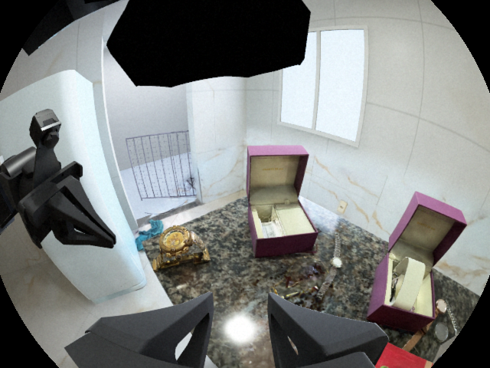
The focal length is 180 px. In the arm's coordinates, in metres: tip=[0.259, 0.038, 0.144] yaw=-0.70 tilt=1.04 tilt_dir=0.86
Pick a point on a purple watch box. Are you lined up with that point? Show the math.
Purple watch box: pixel (428, 215)
Where the gripper would land, going straight down: (242, 342)
Gap right in the picture ≈ 0.300 m
Gap up in the picture ≈ 0.084 m
Picture right, in the arm's axes = (cos(yaw), sin(yaw)) = (cos(-0.70), sin(-0.70)) = (0.765, -0.644)
Picture up, in the arm's axes = (-sin(yaw), cos(yaw)) = (0.644, 0.765)
Move = gap right * picture right + gap up * picture up = 0.300 * (0.765, -0.644) + 0.084 * (0.644, 0.765) = (0.284, -0.129) m
Target = tip + move = (0.259, 0.038) + (0.284, -0.129) = (0.543, -0.091) m
Length of the move = sqrt(0.284^2 + (-0.129)^2) = 0.312 m
Lined up (within 0.02 m)? 0.312 >= 0.02, so no
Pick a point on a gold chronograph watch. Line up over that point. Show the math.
Gold chronograph watch: pixel (171, 238)
Where the gripper would land, going straight down: (242, 342)
Gap right in the picture ≈ -0.110 m
Gap up in the picture ≈ 0.134 m
Picture right, in the arm's axes = (cos(yaw), sin(yaw)) = (cos(-0.70), sin(-0.70)) = (0.765, -0.644)
Picture up, in the arm's axes = (-sin(yaw), cos(yaw)) = (0.644, 0.765)
Move = gap right * picture right + gap up * picture up = -0.110 * (0.765, -0.644) + 0.134 * (0.644, 0.765) = (0.002, 0.173) m
Target = tip + move = (0.259, 0.038) + (0.002, 0.173) = (0.261, 0.211) m
Length of the move = sqrt(0.002^2 + 0.173^2) = 0.173 m
Lined up already (within 0.02 m)? 0.173 >= 0.02, so no
